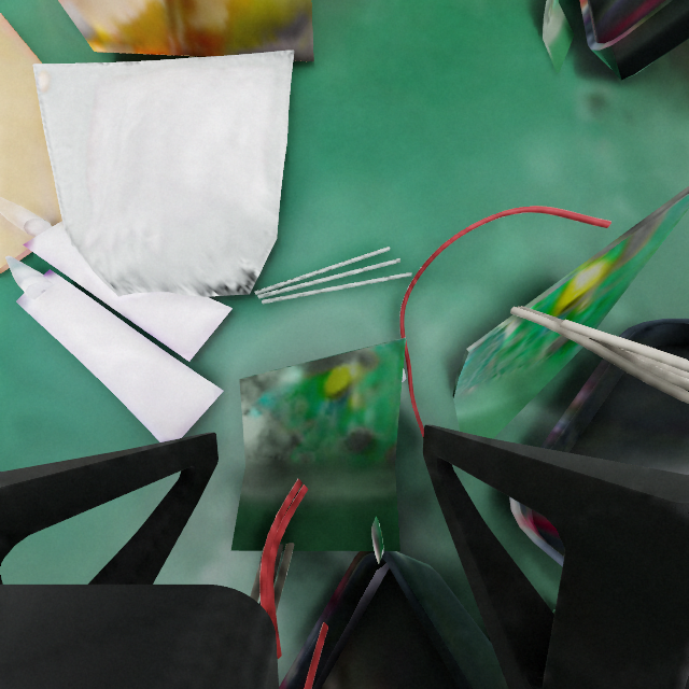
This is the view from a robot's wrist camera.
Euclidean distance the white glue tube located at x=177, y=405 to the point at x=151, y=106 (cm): 15
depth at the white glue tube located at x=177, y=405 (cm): 12
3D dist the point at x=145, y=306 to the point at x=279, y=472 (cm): 11
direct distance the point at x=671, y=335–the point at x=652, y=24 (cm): 19
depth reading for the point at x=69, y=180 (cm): 13
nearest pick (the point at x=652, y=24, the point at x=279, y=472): point at x=279, y=472
